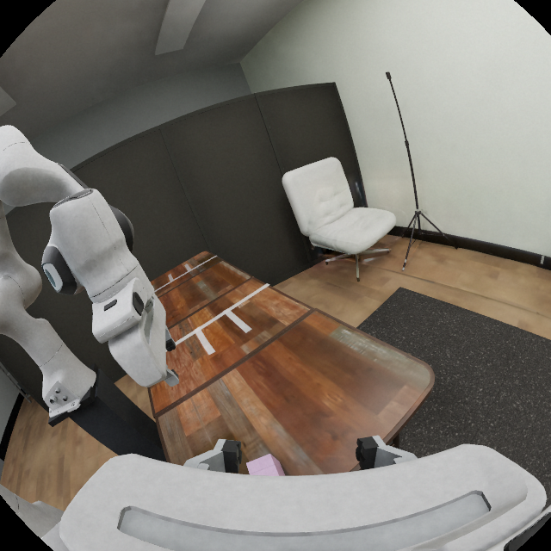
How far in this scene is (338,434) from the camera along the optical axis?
1.300ft

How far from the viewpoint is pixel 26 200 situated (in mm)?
267

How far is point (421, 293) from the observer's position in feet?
5.28

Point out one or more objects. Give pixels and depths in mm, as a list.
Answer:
- chair (306, 184): 1923 mm

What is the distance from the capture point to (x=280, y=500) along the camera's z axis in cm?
7.1

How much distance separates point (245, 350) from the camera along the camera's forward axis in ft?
2.33

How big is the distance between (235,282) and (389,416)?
0.90 m

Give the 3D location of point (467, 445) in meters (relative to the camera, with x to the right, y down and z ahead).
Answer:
(0.103, 0.092, 0.082)

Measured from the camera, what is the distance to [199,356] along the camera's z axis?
75.4 centimetres

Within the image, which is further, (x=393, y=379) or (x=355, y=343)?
(x=355, y=343)

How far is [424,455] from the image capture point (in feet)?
2.34

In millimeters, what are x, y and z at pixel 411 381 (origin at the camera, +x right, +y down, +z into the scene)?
(282, 224, 431)

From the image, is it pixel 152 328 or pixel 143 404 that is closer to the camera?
pixel 152 328

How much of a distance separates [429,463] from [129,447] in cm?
86.5

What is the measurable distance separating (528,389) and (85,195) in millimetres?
1650

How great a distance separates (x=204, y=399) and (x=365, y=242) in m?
1.54

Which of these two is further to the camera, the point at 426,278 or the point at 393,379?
the point at 426,278

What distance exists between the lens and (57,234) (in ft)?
0.72
